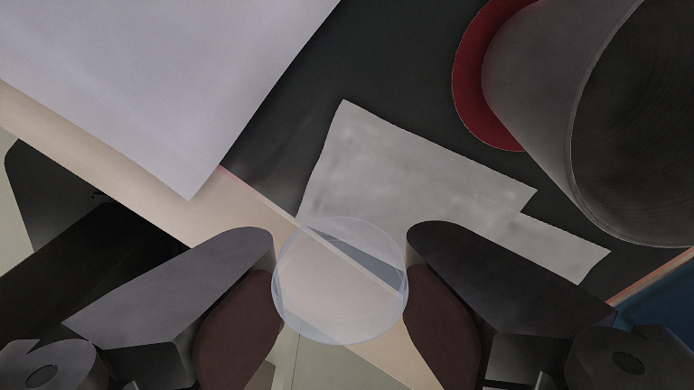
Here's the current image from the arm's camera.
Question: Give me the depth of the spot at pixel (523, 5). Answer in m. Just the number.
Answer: 0.167

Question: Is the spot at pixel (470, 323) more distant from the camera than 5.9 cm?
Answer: yes

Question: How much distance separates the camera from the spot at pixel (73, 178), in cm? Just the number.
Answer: 74.0

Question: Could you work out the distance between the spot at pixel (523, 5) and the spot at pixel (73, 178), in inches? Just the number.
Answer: 34.7

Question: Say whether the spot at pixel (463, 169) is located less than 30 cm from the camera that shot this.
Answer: yes

